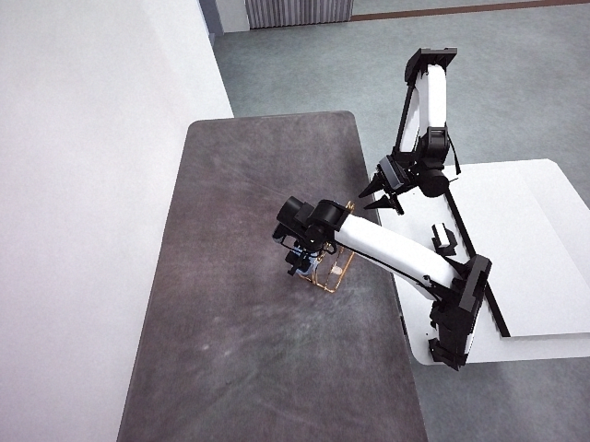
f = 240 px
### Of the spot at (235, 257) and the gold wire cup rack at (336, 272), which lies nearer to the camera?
gold wire cup rack at (336, 272)

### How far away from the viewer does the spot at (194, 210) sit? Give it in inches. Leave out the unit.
36.3

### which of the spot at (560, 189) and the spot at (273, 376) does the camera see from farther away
spot at (560, 189)

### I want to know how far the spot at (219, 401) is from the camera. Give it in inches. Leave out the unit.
25.3

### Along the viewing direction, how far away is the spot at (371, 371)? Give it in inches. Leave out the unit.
25.8

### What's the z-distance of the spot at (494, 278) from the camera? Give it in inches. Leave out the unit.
28.5

